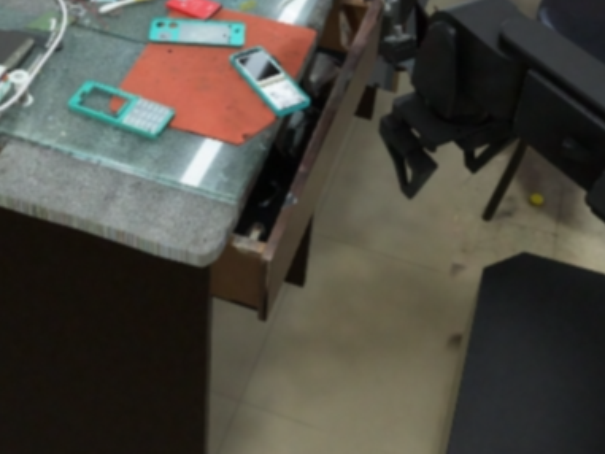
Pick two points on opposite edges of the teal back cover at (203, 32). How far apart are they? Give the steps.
Actual size ~ 12.8 cm
Edges: (149, 30), (244, 35)
Size in the image = sqrt((244 - 149)**2 + (35 - 30)**2) = 95 px
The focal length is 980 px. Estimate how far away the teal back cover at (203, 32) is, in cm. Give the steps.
Depth = focal length * actual size / size in the image = 980 * 12.8 / 95 = 132.0 cm
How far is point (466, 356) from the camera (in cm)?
155.5
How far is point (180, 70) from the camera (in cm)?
125.8
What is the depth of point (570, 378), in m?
1.527
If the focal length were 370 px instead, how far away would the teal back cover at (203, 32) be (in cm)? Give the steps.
Depth = focal length * actual size / size in the image = 370 * 12.8 / 95 = 49.9 cm
